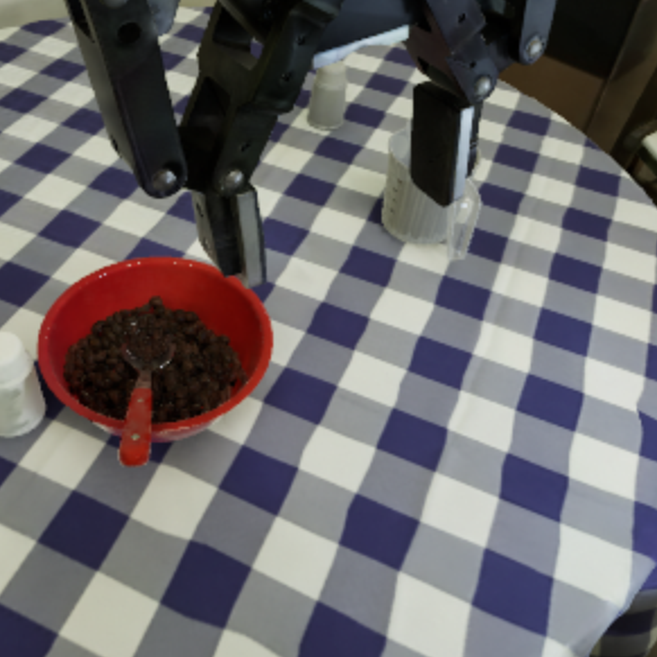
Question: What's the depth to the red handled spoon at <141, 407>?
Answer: 476 mm

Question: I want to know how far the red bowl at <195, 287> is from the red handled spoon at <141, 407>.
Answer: 143 mm

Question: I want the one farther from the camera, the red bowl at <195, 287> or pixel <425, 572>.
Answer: the red bowl at <195, 287>

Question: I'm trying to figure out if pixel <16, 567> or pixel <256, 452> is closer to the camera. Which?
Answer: pixel <16, 567>

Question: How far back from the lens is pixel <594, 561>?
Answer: 525 mm

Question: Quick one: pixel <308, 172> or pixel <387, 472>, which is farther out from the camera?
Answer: pixel <308, 172>

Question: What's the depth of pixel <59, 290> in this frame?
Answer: 625 mm

